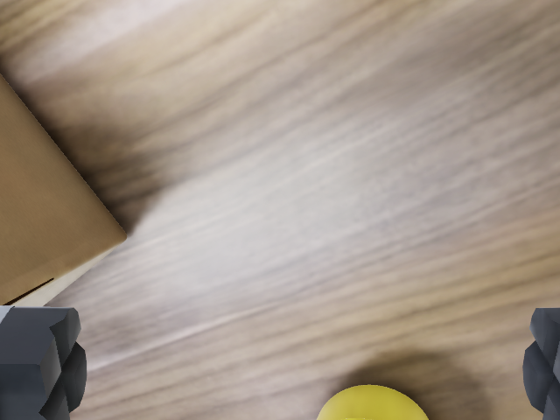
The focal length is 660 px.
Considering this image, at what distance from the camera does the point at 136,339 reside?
249 mm

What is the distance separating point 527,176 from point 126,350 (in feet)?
0.515

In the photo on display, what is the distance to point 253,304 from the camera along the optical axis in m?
0.235

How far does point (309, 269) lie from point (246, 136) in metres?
0.050

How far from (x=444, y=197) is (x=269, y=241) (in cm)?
6.1

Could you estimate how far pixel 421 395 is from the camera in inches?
8.98

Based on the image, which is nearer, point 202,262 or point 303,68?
point 303,68

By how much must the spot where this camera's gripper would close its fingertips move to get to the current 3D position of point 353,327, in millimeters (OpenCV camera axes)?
(21, 19, 115)

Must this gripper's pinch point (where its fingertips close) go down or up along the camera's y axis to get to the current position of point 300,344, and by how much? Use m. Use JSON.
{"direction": "down", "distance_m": 0.026}

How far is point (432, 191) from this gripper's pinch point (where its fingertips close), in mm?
111

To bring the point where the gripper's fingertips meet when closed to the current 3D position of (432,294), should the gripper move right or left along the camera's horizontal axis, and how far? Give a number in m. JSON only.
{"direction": "right", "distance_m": 0.047}

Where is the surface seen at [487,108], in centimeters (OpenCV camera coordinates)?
(6.4, -3.1, 20.1)

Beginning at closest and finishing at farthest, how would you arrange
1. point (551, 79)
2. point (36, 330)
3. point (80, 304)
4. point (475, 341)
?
point (36, 330)
point (551, 79)
point (475, 341)
point (80, 304)

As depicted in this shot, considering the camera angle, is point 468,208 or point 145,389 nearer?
point 468,208

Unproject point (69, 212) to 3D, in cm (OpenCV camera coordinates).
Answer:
(-6.9, 0.1, 21.7)

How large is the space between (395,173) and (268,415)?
102 mm

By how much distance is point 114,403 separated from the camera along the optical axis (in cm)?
25.8

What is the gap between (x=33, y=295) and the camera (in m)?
0.188

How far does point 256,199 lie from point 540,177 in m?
0.091

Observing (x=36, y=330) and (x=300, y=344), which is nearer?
(x=36, y=330)

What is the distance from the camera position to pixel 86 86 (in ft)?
0.753

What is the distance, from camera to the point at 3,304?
169mm

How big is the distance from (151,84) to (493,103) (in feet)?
0.367

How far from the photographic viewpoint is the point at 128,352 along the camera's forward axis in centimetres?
25.1

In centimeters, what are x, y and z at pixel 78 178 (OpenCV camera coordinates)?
(-7.1, -1.1, 23.4)

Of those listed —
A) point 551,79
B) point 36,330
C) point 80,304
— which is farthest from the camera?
point 80,304

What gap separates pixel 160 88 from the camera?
224 millimetres
